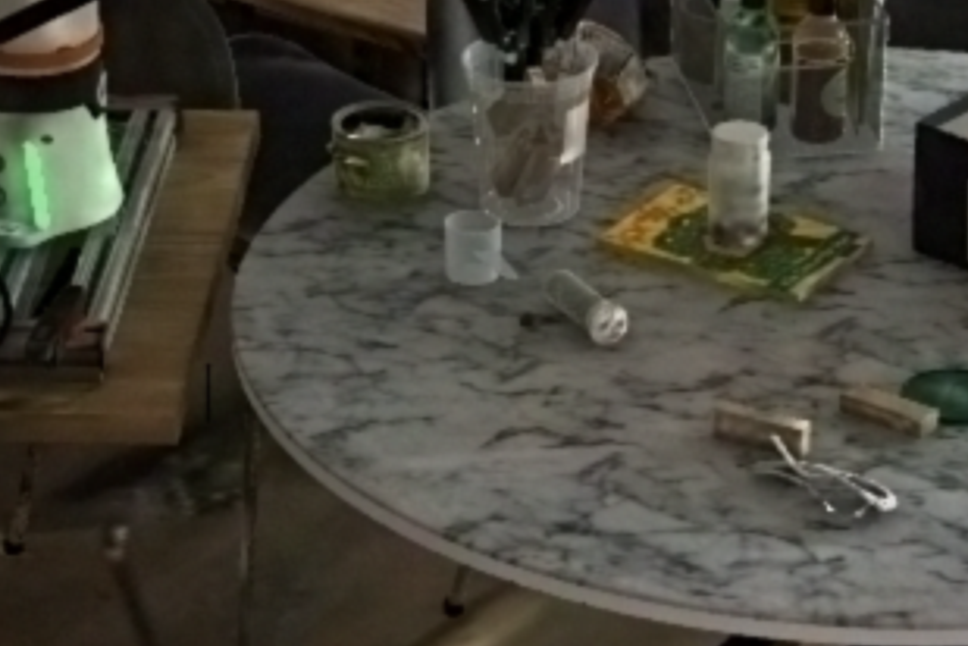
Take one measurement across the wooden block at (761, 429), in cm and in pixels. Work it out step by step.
Actual span ≈ 7.8 cm
Endpoints: (711, 418), (807, 440)
Span in pixels = √((807 − 711)² + (440 − 418)²) = 98 px
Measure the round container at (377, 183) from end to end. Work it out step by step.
Actual span ≈ 8.0 cm
Endpoints: (335, 152), (429, 152)
Span in pixels = 429 − 335 = 94 px
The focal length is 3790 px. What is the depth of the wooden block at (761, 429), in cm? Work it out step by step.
Depth = focal length × actual span ÷ span in pixels = 3790 × 7.8 ÷ 98 = 301.7 cm
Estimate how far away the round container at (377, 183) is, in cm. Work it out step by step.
Depth = focal length × actual span ÷ span in pixels = 3790 × 8.0 ÷ 94 = 322.6 cm
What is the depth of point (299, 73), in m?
4.228
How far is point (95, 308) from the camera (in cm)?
306.7
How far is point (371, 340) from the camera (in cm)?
303.8
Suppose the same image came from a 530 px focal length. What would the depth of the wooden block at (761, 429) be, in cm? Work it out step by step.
Depth = focal length × actual span ÷ span in pixels = 530 × 7.8 ÷ 98 = 42.2 cm
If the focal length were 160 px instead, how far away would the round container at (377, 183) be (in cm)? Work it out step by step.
Depth = focal length × actual span ÷ span in pixels = 160 × 8.0 ÷ 94 = 13.6 cm
